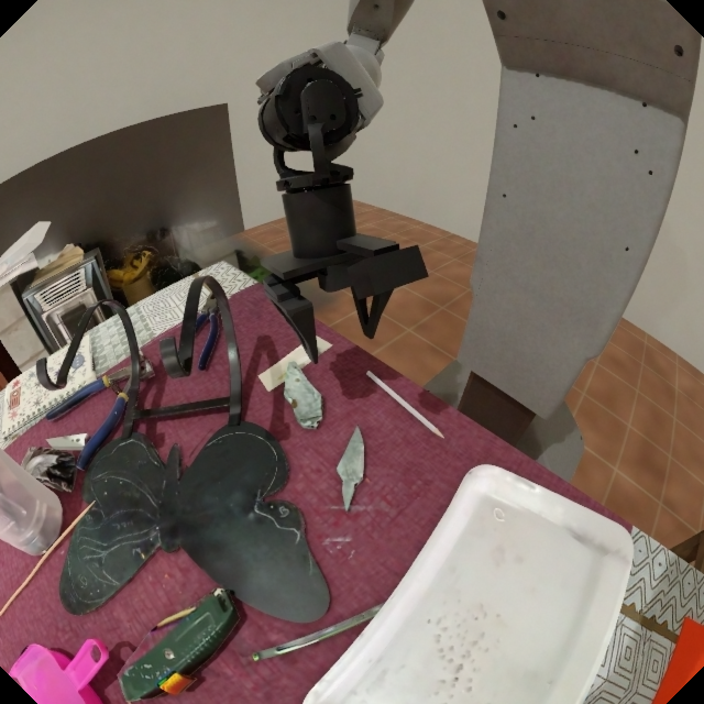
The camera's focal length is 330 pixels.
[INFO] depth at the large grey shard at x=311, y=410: 36.2 cm
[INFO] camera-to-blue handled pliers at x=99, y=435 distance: 31.2 cm
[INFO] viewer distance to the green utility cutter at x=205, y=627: 17.6 cm
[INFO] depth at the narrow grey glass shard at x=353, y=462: 31.3 cm
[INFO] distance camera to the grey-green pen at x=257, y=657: 17.1 cm
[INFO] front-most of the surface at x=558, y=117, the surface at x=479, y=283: the surface at x=558, y=117
